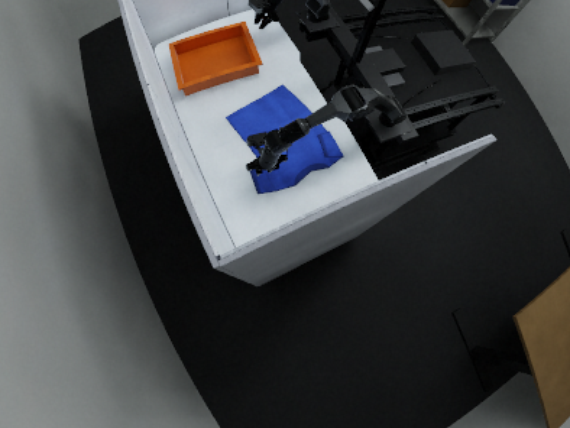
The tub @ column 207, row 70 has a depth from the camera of 1.33 m.
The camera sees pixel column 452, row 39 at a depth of 1.39 m.
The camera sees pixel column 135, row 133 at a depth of 2.04 m.
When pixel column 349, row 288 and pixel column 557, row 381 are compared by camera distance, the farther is pixel column 349, row 288.
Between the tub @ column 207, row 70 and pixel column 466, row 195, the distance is 1.79 m.
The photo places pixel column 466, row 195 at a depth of 2.02 m.
